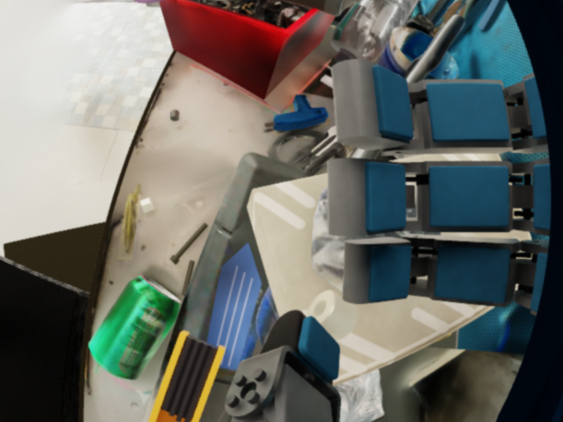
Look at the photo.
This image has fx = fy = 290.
Is it the dark grey bolt at (183,249) or the green drink can at (139,315) that's farther from the camera?
=> The dark grey bolt
is the spot at pixel (468,357) more distant from the lens than the spot at pixel (263,42)
True or false?
=> False
need distance the green drink can at (139,315) to the red parts tray at (239,36)
=> About 32.1 cm
what depth is the spot at pixel (263,355) at
=> About 8.6 cm
Quick check: how far is the dark grey bolt at (183,249) from the spot at pixel (522,118)?
=> About 31.5 cm
Which one is less deep in the scene, the spot at pixel (358,185) or the red parts tray at (239,36)?
=> The spot at pixel (358,185)
